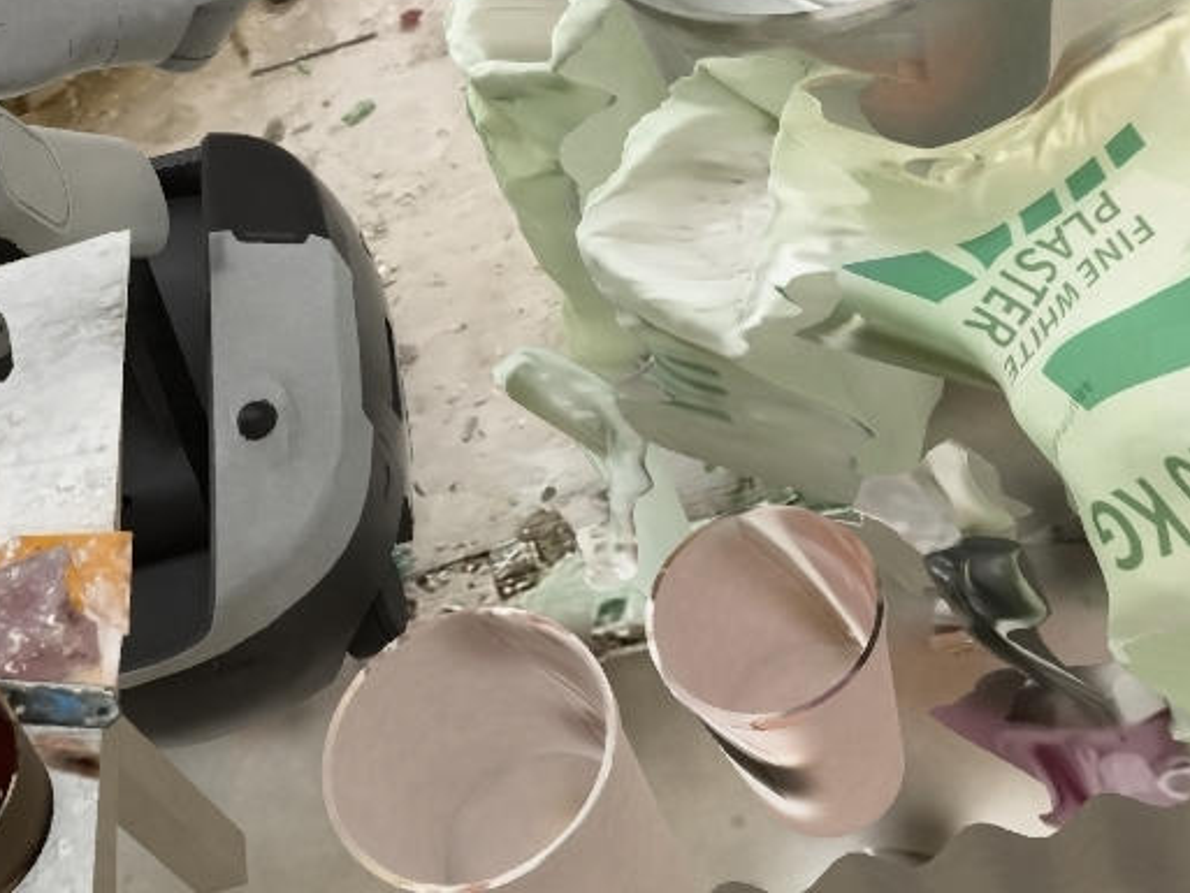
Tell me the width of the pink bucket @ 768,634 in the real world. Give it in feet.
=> roughly 0.7 ft
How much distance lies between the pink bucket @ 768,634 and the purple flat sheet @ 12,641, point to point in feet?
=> Roughly 2.9 ft in a straight line.
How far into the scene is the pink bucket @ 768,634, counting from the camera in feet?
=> The pink bucket @ 768,634 sits about 7.0 ft away.
